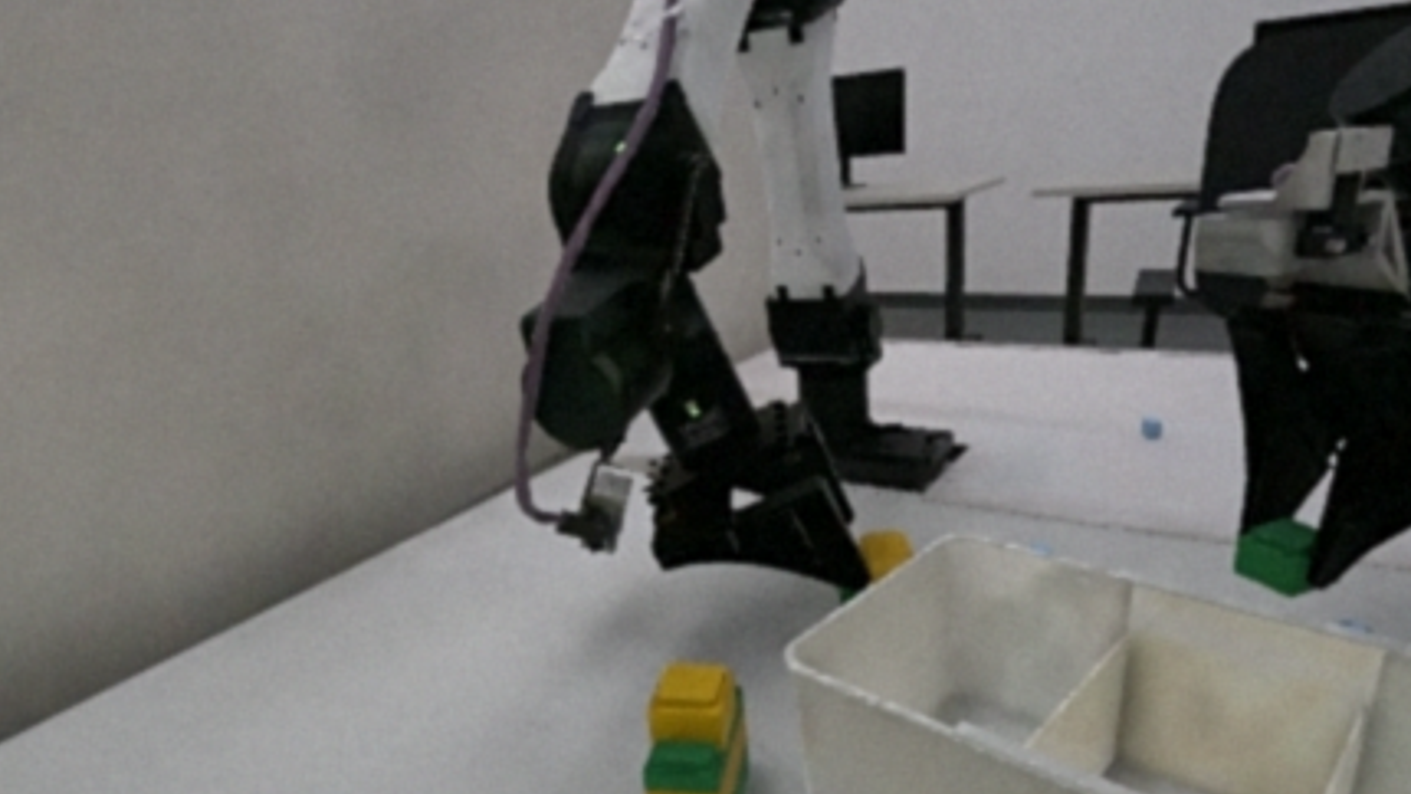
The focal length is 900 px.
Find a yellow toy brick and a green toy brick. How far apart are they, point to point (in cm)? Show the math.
Yellow toy brick: pixel (680, 707), depth: about 37.8 cm
Green toy brick: pixel (680, 756), depth: about 37.2 cm
Difference across the image: about 1.9 cm
Depth difference = 37.8 - 37.2 = 0.6 cm
Distance = sqrt(difference across the image^2 + depth difference^2) = sqrt(1.9^2 + 0.6^2) = 2.0 cm
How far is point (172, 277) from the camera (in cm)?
61.5
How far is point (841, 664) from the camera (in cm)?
38.9
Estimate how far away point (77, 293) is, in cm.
57.2
